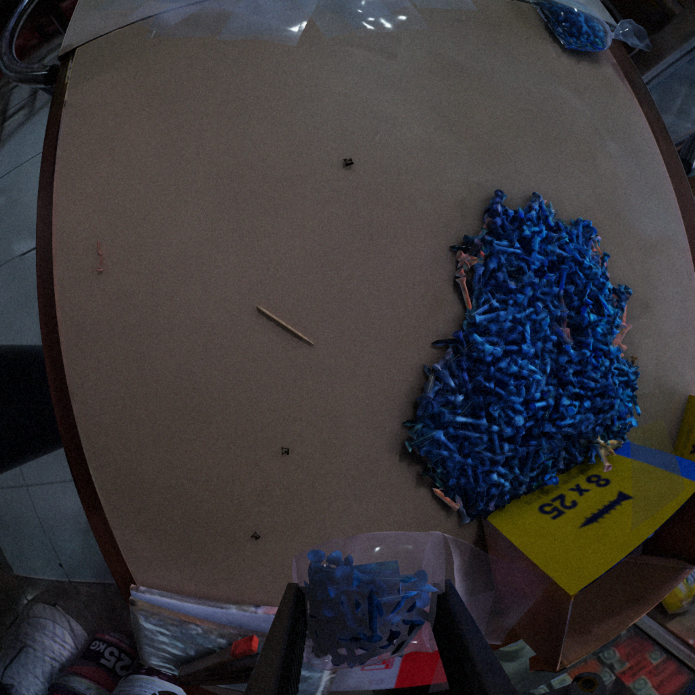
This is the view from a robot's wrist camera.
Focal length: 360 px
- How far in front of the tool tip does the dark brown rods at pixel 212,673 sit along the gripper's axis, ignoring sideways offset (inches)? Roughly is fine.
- ~2 inches
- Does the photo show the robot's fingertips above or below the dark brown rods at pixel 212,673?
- above
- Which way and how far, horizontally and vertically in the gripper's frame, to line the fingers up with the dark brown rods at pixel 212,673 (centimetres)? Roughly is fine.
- left 11 centimetres; down 14 centimetres
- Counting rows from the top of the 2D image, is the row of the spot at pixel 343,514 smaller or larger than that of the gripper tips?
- smaller
